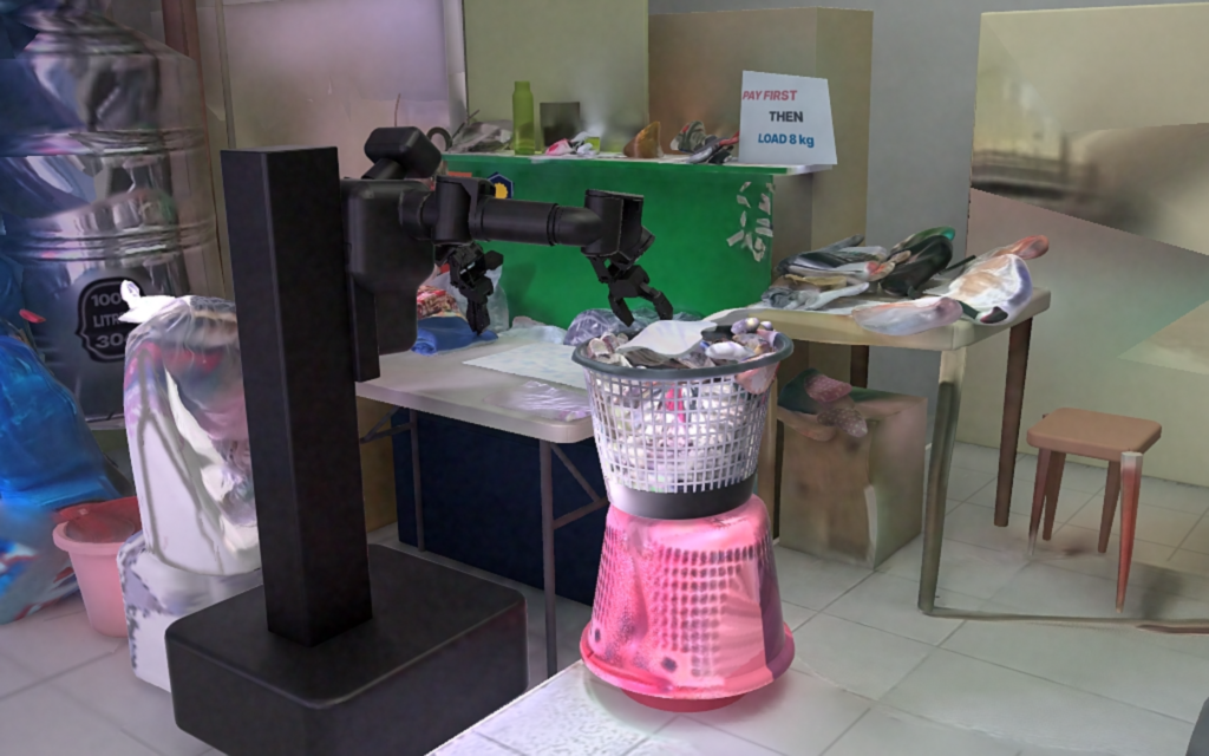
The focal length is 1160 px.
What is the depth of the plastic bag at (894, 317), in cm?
259.1
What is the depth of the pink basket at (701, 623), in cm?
243.8
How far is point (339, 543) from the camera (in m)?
2.433
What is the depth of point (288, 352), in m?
2.260
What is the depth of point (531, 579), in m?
3.391
